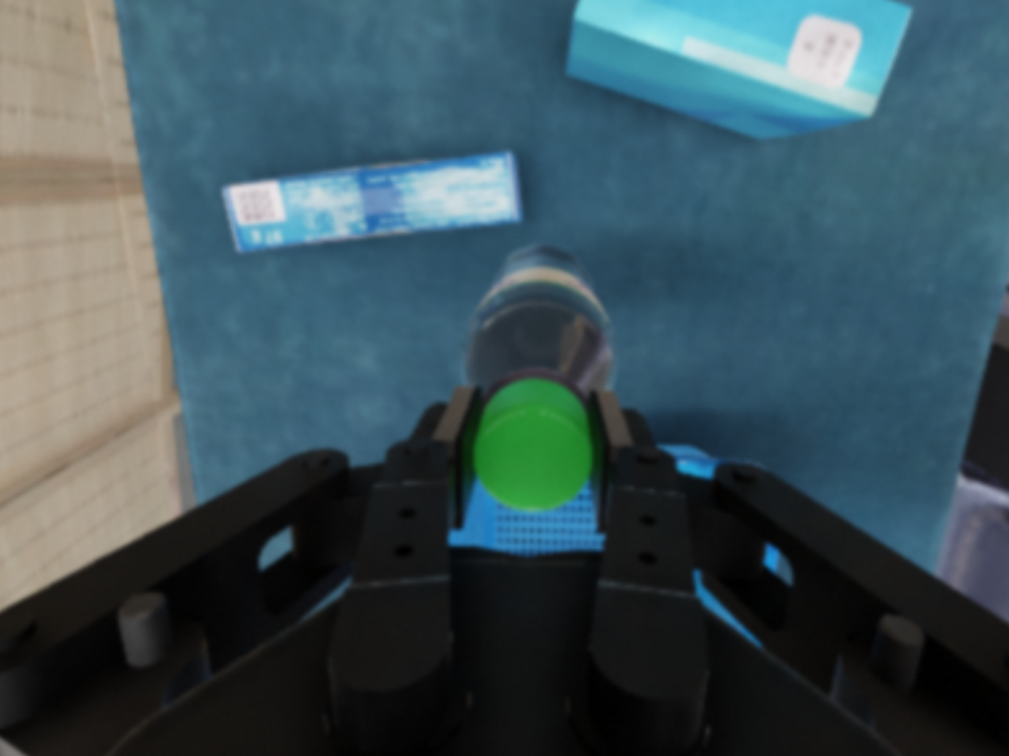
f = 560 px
Q1. 0.8 in: is the narrow box at x=492, y=190 wider than that?
A1. yes

Q2. What depth does the camera see the dark soda bottle at x=534, y=306 at? Measure in inches. Round it. Tell me briefly.
A2. 8 in, roughly.

Q3. How far away from the viewer does the narrow box at x=492, y=190 sit? Measure in inches. Round it. Tell me briefly.
A3. The narrow box at x=492, y=190 sits about 16 in away.

Q4. how long is the narrow box at x=492, y=190
Measure in inches. Round it. Tell me briefly.
A4. around 8 in

